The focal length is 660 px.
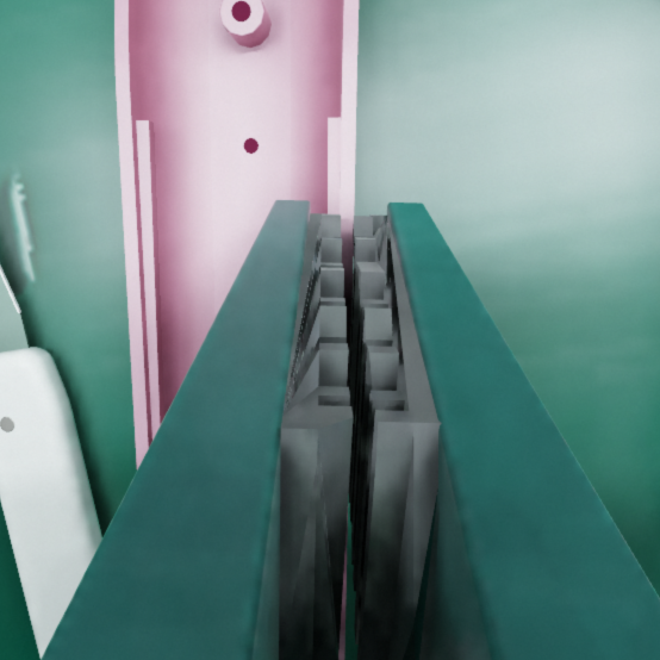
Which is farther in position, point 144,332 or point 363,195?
point 363,195

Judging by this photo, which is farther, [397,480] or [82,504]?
[82,504]

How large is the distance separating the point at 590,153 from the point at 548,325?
0.031 m

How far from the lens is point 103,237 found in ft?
0.426

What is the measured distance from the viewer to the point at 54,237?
0.131 m

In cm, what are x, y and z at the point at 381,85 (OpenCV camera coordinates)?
(0.9, -4.4, 12.0)

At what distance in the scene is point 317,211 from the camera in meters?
0.085

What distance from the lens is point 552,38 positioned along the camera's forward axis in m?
0.115

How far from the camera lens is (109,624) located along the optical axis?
0.024 m

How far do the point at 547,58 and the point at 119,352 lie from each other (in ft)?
0.318

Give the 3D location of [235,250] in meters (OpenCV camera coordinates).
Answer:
(-0.013, -0.011, 0.089)

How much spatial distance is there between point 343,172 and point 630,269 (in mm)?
67

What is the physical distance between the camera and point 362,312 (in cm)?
5.2

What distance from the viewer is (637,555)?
0.126m

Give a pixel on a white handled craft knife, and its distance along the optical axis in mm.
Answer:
[47, 543], 132 mm

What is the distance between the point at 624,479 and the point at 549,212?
0.052m

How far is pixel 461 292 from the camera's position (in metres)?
0.053

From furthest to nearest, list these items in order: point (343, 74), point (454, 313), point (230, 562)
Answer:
point (343, 74) > point (454, 313) > point (230, 562)
